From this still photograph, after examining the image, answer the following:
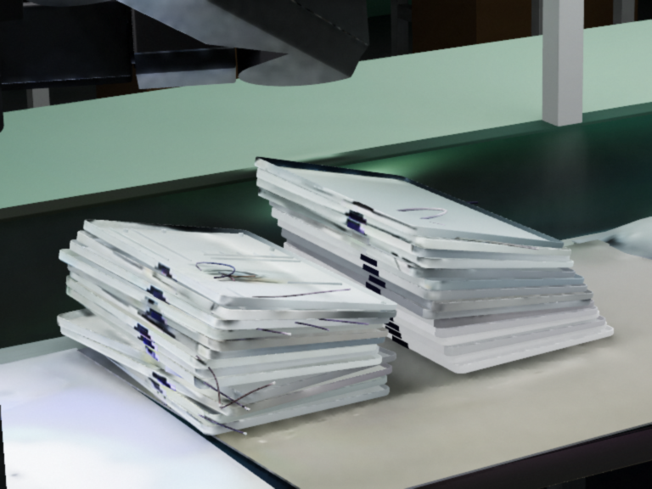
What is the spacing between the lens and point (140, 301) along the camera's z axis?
6.321 ft

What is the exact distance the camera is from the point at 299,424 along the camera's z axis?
1.870 metres

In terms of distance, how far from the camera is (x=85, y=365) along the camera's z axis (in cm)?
203.1

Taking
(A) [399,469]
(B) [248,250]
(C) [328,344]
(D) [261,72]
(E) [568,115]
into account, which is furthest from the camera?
(E) [568,115]

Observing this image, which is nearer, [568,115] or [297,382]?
[297,382]

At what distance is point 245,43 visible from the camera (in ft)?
5.102

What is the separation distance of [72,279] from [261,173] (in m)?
0.218

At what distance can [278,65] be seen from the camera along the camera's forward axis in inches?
64.38

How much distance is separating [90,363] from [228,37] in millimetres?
587

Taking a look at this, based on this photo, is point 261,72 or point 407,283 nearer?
point 261,72

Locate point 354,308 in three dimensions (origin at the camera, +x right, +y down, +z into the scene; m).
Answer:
(0.025, 0.057, 1.898)

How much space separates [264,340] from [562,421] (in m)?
0.269

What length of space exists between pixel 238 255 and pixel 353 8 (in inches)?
17.23

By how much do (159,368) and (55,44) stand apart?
415mm

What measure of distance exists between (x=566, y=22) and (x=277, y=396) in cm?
106.0

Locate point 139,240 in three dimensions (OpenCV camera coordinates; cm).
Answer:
(-17.7, -0.4, 203.0)

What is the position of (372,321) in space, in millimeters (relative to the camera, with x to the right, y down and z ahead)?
(41, 69, 1911)

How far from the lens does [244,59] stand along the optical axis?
1640mm

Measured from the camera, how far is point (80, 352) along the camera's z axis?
2050 mm

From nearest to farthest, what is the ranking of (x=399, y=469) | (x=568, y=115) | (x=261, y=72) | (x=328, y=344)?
1. (x=261, y=72)
2. (x=399, y=469)
3. (x=328, y=344)
4. (x=568, y=115)

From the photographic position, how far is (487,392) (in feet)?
6.328

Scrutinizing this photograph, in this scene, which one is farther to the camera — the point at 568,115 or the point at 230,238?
the point at 568,115

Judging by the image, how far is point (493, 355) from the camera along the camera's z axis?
2011mm
